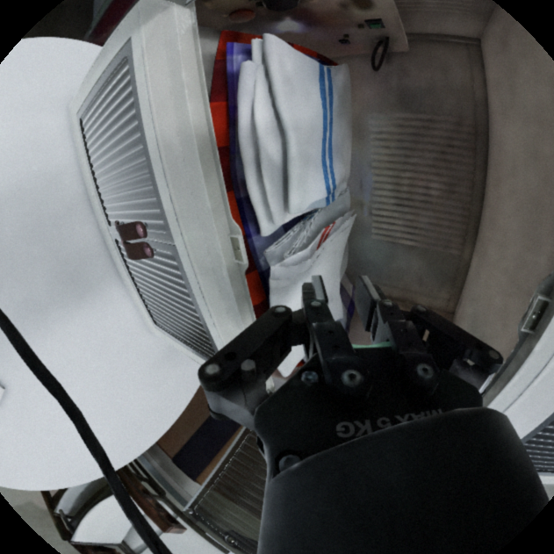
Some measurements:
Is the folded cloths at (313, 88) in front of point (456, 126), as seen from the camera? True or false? True
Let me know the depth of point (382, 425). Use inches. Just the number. 2.2
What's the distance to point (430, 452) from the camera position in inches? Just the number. 1.1
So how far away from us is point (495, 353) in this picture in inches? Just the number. 2.8
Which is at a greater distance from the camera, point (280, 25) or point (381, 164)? point (381, 164)
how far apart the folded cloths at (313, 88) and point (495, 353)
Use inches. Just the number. 8.1
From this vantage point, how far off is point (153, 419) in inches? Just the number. 18.8
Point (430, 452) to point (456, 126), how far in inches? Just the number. 14.7
